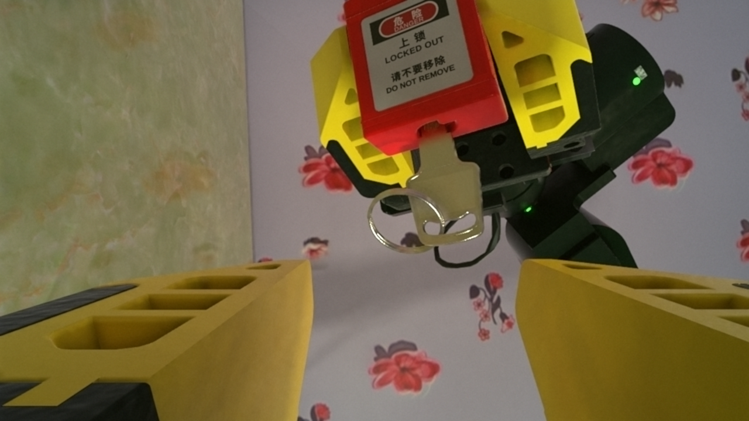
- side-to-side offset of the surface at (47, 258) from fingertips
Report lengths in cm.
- Left 18.7 cm.
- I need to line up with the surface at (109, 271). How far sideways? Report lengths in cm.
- Left 18.8 cm.
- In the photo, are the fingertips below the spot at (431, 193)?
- Yes.
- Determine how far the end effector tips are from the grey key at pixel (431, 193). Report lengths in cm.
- About 3.4 cm.
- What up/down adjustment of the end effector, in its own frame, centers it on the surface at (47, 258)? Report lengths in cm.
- Down 6.7 cm.
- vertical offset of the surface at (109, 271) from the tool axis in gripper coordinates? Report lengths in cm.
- Down 10.4 cm.
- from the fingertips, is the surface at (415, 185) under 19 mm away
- No.
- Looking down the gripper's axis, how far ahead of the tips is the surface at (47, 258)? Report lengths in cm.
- About 12.9 cm.
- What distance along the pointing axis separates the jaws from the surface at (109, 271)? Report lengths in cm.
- About 17.7 cm.
